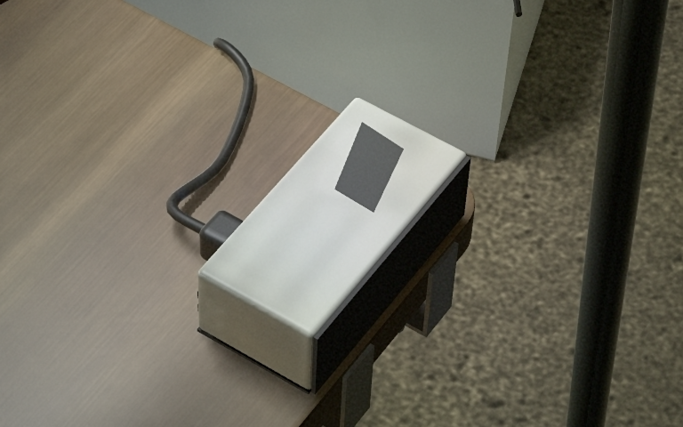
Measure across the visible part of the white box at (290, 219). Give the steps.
Real size: about 14.2 cm
Endpoints: (225, 347), (353, 99)
Apparent size = sqrt((353 - 225)^2 + (347 - 99)^2) = 279 px
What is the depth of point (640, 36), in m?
1.347
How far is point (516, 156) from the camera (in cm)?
237.8
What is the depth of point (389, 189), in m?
1.170
